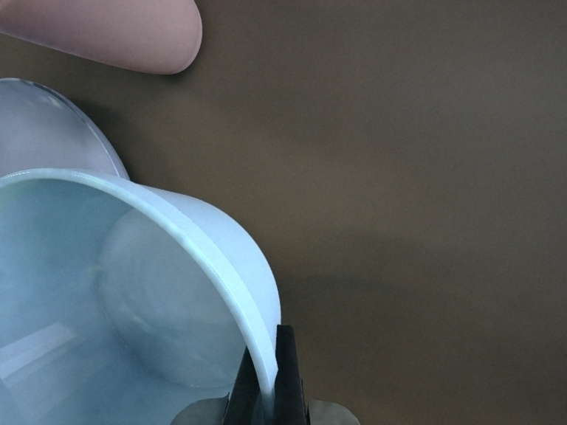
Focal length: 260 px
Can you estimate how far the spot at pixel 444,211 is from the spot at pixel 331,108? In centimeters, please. 9.3 centimetres
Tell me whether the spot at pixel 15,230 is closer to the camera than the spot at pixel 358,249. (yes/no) Yes
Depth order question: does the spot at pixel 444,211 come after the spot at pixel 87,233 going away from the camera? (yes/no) Yes
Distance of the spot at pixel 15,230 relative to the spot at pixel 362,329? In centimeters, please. 19.1 centimetres
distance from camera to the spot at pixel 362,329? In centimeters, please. 18.1 centimetres
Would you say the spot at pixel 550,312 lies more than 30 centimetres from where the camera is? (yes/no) No
